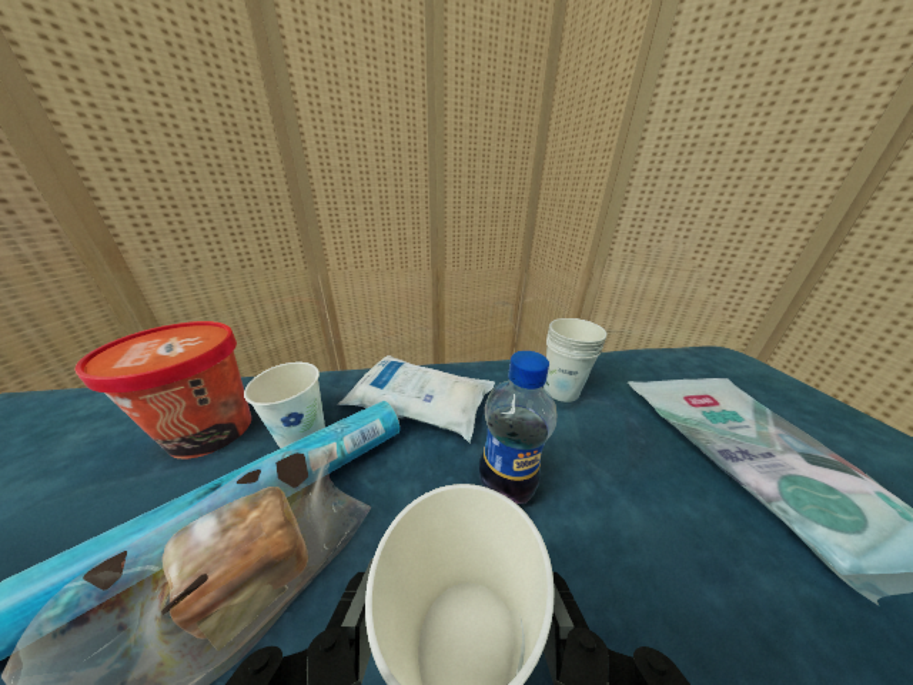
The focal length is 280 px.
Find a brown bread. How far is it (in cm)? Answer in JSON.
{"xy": [206, 585], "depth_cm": 16.1}
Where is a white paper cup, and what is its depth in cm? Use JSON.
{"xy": [432, 548], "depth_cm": 15.1}
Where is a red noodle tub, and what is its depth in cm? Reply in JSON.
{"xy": [218, 415], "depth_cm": 31.1}
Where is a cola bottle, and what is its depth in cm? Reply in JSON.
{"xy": [502, 455], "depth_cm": 24.3}
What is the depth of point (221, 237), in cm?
80.0
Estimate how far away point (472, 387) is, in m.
0.39
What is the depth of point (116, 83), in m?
0.59
